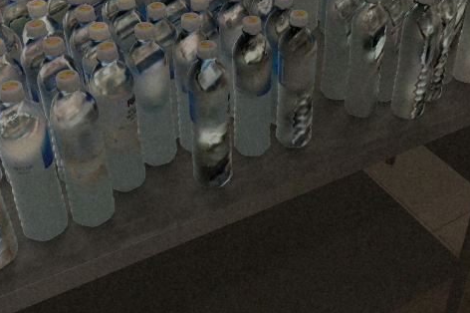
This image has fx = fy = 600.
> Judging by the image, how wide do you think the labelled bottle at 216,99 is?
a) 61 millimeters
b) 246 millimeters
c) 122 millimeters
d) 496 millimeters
a) 61 millimeters
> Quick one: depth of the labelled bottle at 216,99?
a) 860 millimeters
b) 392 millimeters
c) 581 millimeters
a) 860 millimeters
